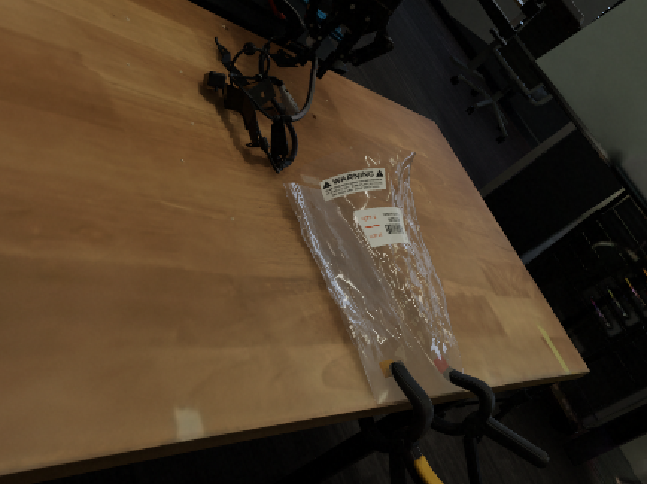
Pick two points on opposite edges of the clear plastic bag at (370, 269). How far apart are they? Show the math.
Actual span ≈ 28.1 cm
Edges: (344, 149), (400, 400)
Span in pixels = sqrt((400 - 344)^2 + (400 - 149)^2) = 257 px
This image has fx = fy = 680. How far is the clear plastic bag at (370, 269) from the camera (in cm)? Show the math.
Depth = focal length * actual span / span in pixels = 680 * 28.1 / 257 = 74.4 cm
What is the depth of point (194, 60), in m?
0.83
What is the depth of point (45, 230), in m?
0.50
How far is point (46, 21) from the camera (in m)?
0.66
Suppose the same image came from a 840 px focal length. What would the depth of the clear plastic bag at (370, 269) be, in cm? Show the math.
Depth = focal length * actual span / span in pixels = 840 * 28.1 / 257 = 91.8 cm
